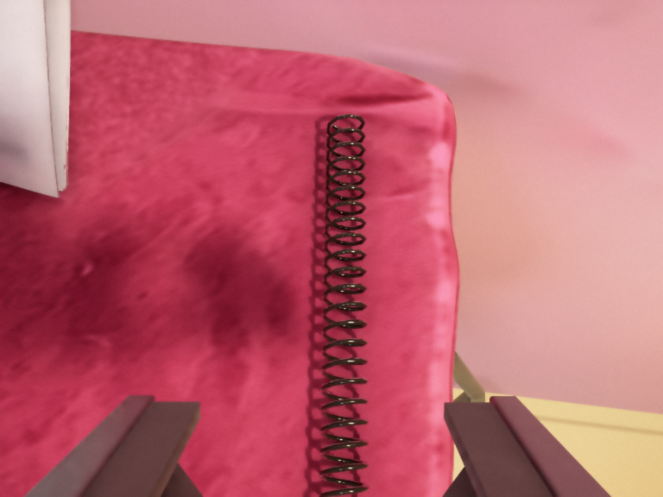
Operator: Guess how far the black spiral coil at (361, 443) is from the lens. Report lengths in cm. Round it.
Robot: around 16 centimeters
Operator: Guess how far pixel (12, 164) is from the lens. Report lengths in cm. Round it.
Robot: around 20 centimeters
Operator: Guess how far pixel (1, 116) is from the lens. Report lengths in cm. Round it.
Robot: around 20 centimeters
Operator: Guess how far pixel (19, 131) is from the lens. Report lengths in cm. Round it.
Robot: around 20 centimeters
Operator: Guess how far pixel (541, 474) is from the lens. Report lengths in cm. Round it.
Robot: around 7 centimeters
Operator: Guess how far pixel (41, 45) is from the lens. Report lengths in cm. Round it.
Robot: around 18 centimeters
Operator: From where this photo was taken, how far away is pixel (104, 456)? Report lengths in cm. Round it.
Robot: around 7 centimeters
